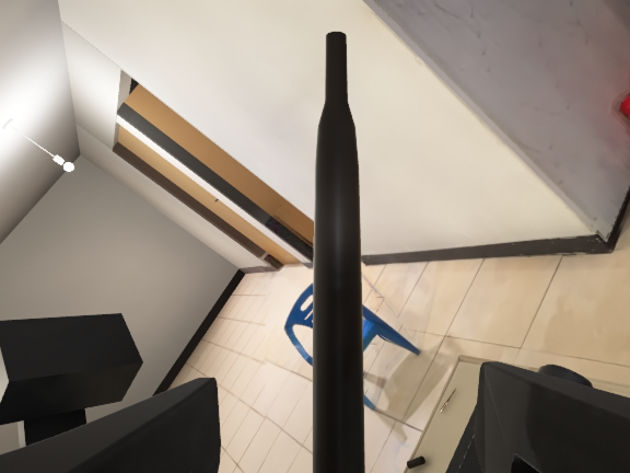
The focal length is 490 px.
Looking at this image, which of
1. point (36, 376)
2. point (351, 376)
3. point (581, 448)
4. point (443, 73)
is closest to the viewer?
point (581, 448)

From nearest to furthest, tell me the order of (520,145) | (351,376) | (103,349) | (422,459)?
(351,376), (103,349), (422,459), (520,145)

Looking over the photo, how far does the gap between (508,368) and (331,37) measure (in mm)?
66

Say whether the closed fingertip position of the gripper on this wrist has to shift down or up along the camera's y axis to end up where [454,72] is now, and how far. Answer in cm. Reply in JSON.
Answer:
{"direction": "up", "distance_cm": 55.7}

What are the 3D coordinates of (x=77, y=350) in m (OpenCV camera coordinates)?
(-0.079, 0.038, 0.167)

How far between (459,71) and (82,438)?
172.6 cm

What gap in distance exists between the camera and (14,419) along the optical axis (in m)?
0.160

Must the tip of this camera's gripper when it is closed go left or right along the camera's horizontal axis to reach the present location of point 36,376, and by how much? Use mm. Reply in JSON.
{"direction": "left", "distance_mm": 90}

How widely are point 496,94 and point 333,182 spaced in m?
1.745

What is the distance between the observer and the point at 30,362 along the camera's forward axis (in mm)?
155

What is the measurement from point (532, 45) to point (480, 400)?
77.46 inches

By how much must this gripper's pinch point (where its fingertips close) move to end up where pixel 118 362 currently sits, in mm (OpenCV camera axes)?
(-73, 17, 94)

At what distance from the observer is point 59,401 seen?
166 millimetres

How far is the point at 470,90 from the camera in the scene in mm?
1613

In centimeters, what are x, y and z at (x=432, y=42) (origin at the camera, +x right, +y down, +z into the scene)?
(37.6, -61.9, 156.7)

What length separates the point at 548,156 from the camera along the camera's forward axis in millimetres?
1729

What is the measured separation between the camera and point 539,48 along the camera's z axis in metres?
1.763

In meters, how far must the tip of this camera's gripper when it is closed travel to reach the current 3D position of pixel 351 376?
0.009

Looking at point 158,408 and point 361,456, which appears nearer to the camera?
point 158,408

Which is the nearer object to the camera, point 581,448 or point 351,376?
point 581,448

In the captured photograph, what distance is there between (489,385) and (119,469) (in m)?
0.050

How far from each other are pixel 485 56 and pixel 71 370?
1753mm

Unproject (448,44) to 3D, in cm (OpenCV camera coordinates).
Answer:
(43.6, -62.3, 159.4)

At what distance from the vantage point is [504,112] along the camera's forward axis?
166.4cm

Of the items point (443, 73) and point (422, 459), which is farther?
point (443, 73)

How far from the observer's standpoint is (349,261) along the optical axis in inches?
3.46

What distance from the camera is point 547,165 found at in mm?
1722
